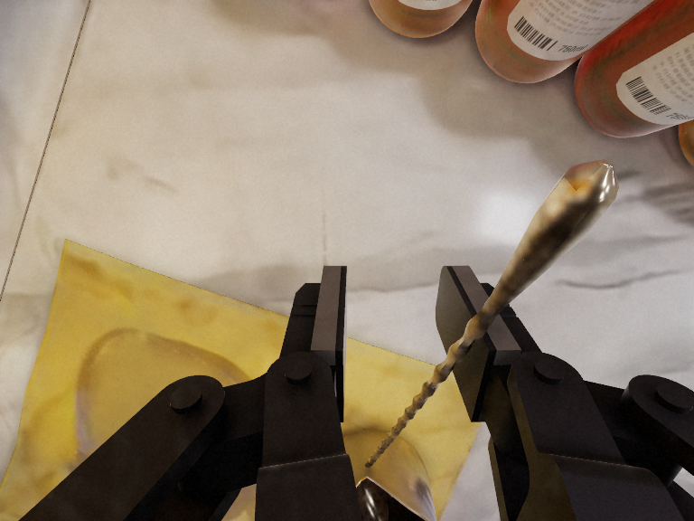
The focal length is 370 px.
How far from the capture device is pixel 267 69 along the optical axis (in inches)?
9.46

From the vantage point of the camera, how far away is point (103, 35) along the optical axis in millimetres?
238

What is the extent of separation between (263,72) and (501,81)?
15.6cm

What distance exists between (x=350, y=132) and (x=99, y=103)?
166 millimetres

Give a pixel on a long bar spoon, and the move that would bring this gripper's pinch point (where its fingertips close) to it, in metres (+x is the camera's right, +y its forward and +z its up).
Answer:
[591, 178], offset (0.014, -0.064, 0.022)

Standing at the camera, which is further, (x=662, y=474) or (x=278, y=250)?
(x=278, y=250)

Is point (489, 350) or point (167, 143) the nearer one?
point (489, 350)

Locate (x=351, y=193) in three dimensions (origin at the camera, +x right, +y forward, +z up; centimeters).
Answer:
(0.3, 24.7, 4.5)

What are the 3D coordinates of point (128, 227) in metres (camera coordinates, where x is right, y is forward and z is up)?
(-0.148, 0.248, 0.022)

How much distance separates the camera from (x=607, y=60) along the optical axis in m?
0.206

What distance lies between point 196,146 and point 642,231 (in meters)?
0.306

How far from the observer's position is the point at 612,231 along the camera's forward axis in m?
0.249

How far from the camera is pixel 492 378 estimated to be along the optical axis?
0.248 feet

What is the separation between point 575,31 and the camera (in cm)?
17.5

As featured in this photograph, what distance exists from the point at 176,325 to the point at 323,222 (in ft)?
0.403

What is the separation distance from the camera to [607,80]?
8.19 inches

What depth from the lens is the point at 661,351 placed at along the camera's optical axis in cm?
25.6
